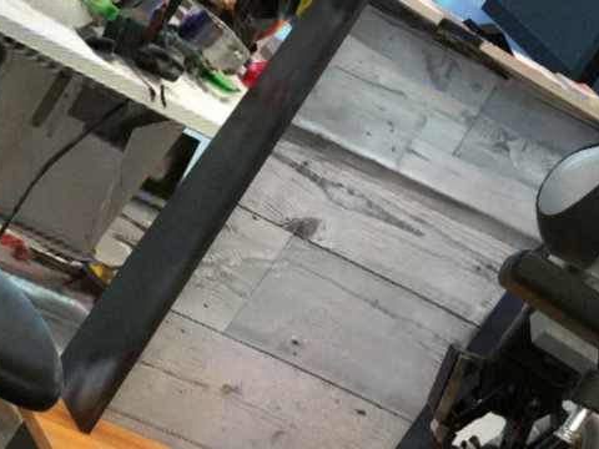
**Question:** Tell me the distance from the viewpoint to the spot at pixel column 496, row 100. In cm, please. No need to be exact. Write numbers in words.
**Answer:** Two hundred twenty-eight centimetres.

**Question:** Range to the spot at pixel column 452, row 177 (cm)? No need to be exact. Write numbers in words.
**Answer:** Two hundred thirty centimetres.

**Question:** Could you tell me how far apart the spot at pixel column 496, row 100 and the spot at pixel column 253, row 225 really are (cm)? No need to be exact. Write numbers in words.
**Answer:** Twenty-four centimetres.

**Question:** How far is the spot at pixel column 146, row 399 away from the spot at pixel column 574, row 215 (cm)? No need to be exact. Write numbers in words.
**Answer:** Forty-seven centimetres.

**Question:** Give the 3D distance separating the spot at pixel column 452, row 177 and the spot at pixel column 159, row 356. In cm, please. No need to be exact. Write numbers in words.
**Answer:** Thirty-one centimetres.

